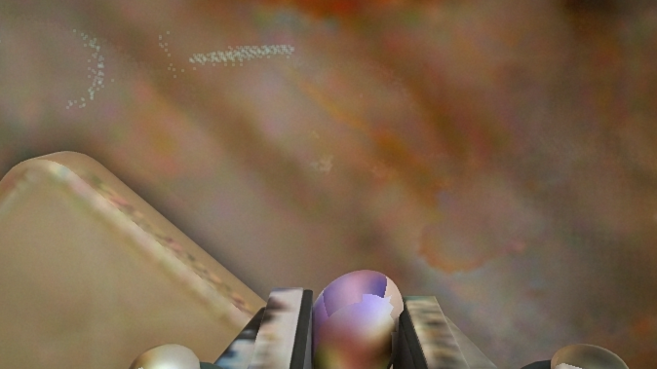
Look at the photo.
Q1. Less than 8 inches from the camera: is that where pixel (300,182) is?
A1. yes

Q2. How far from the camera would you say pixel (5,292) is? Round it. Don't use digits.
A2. five inches

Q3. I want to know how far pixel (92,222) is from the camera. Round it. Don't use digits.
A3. five inches

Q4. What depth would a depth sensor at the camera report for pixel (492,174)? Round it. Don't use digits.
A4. five inches

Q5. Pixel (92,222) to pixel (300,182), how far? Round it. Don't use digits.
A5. two inches

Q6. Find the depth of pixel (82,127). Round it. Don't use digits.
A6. five inches

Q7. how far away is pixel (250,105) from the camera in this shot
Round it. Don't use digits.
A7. five inches

